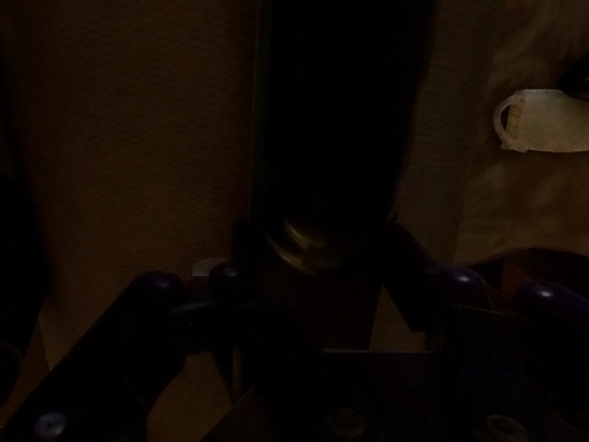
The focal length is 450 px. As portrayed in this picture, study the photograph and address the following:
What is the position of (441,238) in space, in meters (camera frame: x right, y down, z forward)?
(0.064, 0.006, 0.225)

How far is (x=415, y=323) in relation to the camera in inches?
5.82

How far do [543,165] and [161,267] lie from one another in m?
0.31

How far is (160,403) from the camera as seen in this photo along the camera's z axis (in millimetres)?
237

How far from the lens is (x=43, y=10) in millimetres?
153

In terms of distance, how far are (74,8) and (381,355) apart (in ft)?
0.50

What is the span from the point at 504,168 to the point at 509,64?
3.07 inches

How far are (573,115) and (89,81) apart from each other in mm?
336

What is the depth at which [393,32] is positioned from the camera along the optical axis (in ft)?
0.38

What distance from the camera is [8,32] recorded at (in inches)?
6.79

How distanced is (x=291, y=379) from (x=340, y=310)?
0.09m

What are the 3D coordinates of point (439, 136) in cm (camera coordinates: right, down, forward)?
(5.4, -3.5, 18.7)

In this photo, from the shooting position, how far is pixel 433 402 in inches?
3.65

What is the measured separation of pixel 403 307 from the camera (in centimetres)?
15.6

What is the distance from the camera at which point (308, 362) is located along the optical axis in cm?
8.8

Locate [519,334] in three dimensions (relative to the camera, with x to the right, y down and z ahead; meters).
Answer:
(0.056, 0.028, 0.133)

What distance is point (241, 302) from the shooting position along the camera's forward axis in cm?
11.1
